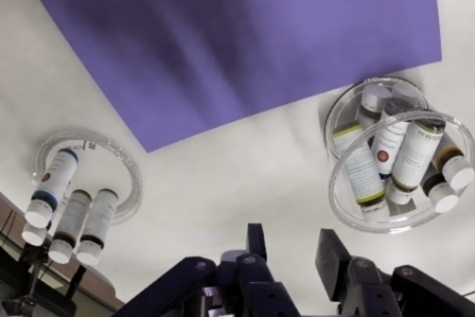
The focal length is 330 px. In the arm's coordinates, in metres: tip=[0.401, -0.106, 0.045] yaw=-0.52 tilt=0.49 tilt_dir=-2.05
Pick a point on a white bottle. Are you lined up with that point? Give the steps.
White bottle: pixel (71, 228)
Spot straight below the gripper: (272, 112)
Offset right in the image ≈ -0.180 m
Offset up in the image ≈ -0.097 m
Image right, in the arm's axes = (cos(yaw), sin(yaw)) = (cos(-0.52), sin(-0.52)) = (0.868, -0.497)
Image up, in the arm's axes = (-sin(yaw), cos(yaw)) = (0.497, 0.868)
Move = offset right × image right + offset up × image up = -0.180 × (0.868, -0.497) + (-0.097) × (0.497, 0.868) = (-0.204, 0.005) m
New position = tip + move = (0.401, -0.106) + (-0.204, 0.005) = (0.197, -0.101) m
Distance to move = √((-0.204)² + 0.005²) = 0.204 m
Lined up (within 0.02 m)? 0.204 ≥ 0.02, so no
